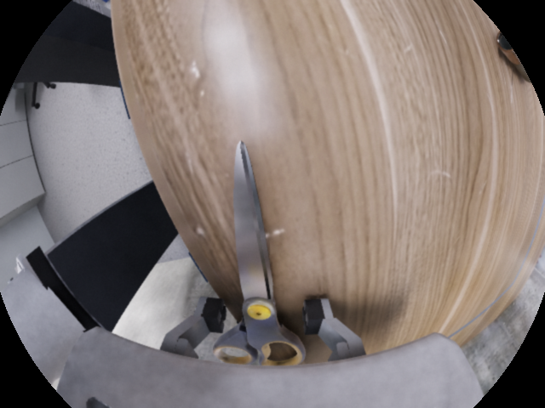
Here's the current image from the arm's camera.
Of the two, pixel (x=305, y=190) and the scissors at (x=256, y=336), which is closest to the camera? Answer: pixel (x=305, y=190)
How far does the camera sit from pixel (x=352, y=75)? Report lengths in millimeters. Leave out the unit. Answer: 67
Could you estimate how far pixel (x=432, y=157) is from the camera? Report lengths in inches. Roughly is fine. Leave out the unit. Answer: 3
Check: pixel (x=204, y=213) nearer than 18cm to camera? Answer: Yes
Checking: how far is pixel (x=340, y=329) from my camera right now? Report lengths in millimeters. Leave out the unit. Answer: 84
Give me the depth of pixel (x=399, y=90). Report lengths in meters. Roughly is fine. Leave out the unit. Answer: 0.07
